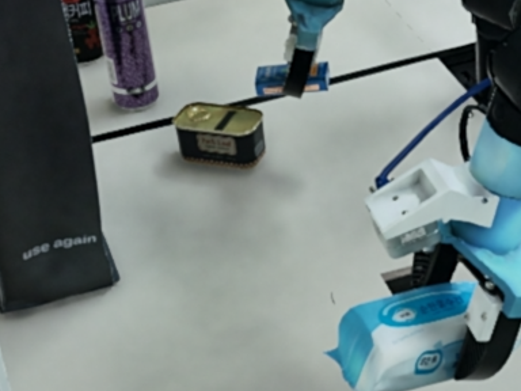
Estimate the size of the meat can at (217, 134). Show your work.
Physical span ~ 10.0 cm
Opposite edges: (175, 129), (264, 141)
Span in pixels = sqrt((264 - 175)**2 + (141 - 129)**2) = 90 px
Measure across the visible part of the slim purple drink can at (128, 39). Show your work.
Physical span ~ 5.5 cm
Opposite edges: (103, 44), (150, 36)
Span in pixels = sqrt((150 - 103)**2 + (44 - 36)**2) = 48 px
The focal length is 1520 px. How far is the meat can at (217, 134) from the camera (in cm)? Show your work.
Depth = focal length * physical span / span in pixels = 1520 * 10.0 / 90 = 168.9 cm
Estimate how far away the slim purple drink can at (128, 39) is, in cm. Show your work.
Depth = focal length * physical span / span in pixels = 1520 * 5.5 / 48 = 174.2 cm
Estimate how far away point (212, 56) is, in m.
1.93
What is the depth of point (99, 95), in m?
1.87
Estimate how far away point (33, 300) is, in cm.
151.6
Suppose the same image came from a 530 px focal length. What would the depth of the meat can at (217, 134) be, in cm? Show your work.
Depth = focal length * physical span / span in pixels = 530 * 10.0 / 90 = 58.9 cm
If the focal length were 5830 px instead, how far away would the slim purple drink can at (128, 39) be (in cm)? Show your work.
Depth = focal length * physical span / span in pixels = 5830 * 5.5 / 48 = 668.0 cm
